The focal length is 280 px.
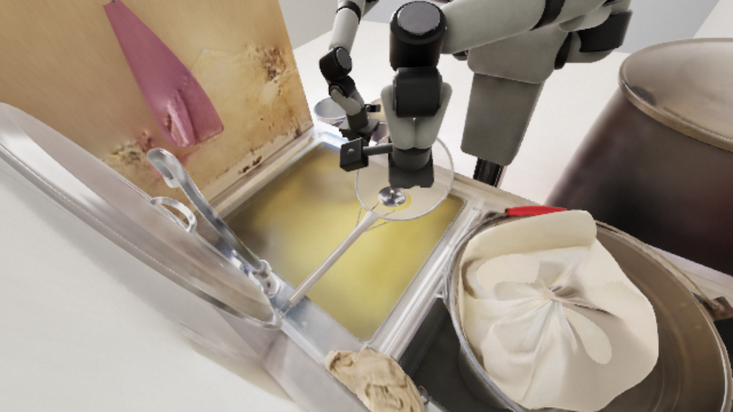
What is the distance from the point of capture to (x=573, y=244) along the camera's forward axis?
0.366 m

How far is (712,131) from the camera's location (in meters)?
0.439

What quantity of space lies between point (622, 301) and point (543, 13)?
364 mm

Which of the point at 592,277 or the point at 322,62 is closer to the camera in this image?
the point at 592,277

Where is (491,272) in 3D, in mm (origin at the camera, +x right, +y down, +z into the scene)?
(191, 102, 420)

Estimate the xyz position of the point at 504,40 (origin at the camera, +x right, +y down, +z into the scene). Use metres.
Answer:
(0.309, -0.371, 0.617)

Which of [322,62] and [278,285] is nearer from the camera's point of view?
[278,285]

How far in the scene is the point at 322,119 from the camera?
6.020ft

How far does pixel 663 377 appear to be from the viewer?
0.370 meters

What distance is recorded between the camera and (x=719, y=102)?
0.467 m

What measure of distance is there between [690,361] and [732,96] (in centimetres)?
44.9

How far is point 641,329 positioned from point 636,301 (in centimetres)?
3.2

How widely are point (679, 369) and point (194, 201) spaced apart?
2.249 feet

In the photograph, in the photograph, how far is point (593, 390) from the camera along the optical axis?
0.381 metres

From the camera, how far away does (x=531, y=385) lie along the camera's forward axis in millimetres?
365

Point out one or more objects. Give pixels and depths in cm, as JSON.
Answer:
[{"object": "strainer", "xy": [372, 179], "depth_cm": 76.9}, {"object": "white cloth bag", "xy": [560, 337], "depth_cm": 36.2}, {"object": "beige rag", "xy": [381, 386], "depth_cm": 41.0}, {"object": "large steel vat lid", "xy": [80, 195], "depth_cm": 22.3}, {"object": "round silver disc", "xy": [385, 197], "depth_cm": 72.9}, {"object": "metal tap spout", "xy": [170, 165], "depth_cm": 37.3}]

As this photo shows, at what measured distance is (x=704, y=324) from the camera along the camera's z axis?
346 millimetres

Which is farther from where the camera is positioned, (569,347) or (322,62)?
(322,62)
